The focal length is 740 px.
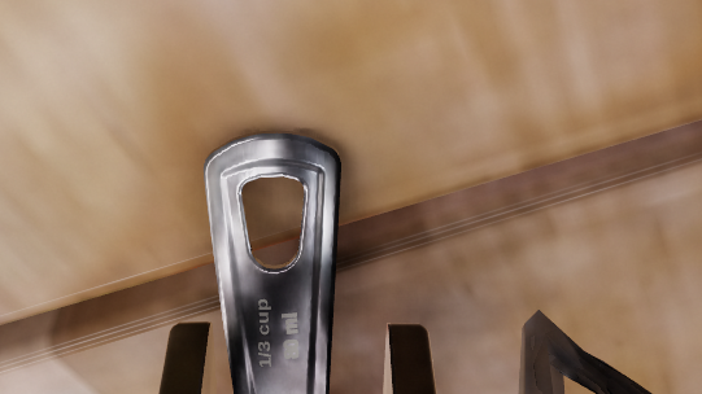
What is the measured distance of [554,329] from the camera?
0.088 metres

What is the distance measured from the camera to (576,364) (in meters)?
0.094

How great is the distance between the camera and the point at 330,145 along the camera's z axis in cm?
11.1

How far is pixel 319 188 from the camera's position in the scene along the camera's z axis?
0.111 meters

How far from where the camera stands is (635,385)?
0.110 meters

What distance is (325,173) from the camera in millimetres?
111

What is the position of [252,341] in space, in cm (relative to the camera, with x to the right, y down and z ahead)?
(-1.5, 2.2, 11.8)

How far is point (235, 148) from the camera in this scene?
108mm

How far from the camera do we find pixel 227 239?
0.112 metres

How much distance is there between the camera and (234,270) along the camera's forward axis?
0.374 feet

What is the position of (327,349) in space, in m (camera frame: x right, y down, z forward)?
(-0.004, 0.023, 0.120)
